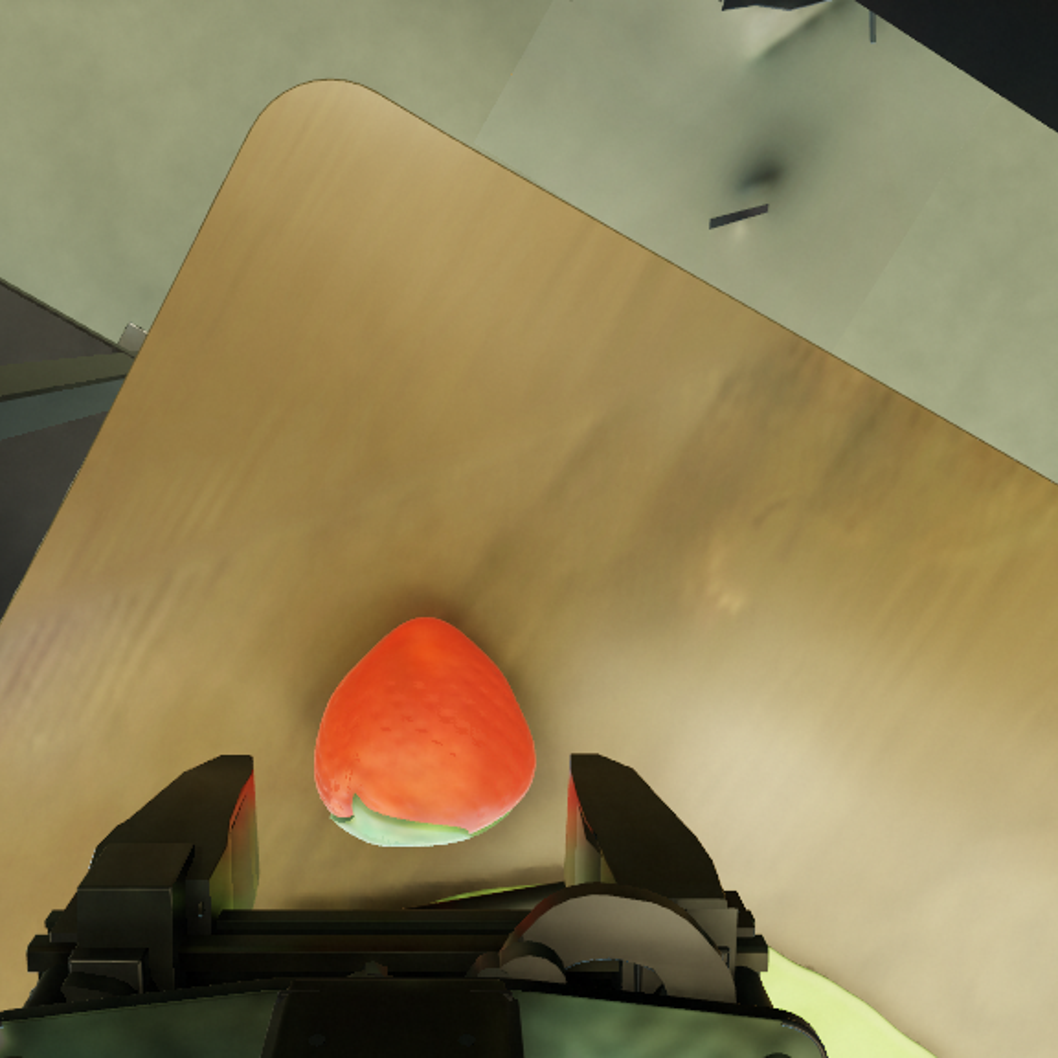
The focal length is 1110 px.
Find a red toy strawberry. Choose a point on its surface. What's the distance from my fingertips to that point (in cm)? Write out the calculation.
Where the fingertips would meet: at (415, 824), depth ≈ 19.4 cm
Red toy strawberry: at (450, 724), depth ≈ 21.3 cm
Forward = object depth - fingertip depth = 21.3 - 19.4 = 1.9 cm
Right of the fingertips ≈ 0.6 cm
Down from the fingertips ≈ -1.4 cm
Straight-line distance = √(forward² + right² + down²) = √(1.9² + 0.6² + (-1.4)²) = 2.4 cm
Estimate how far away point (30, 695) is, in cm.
24.3
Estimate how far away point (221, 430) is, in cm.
23.3
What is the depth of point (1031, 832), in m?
0.252
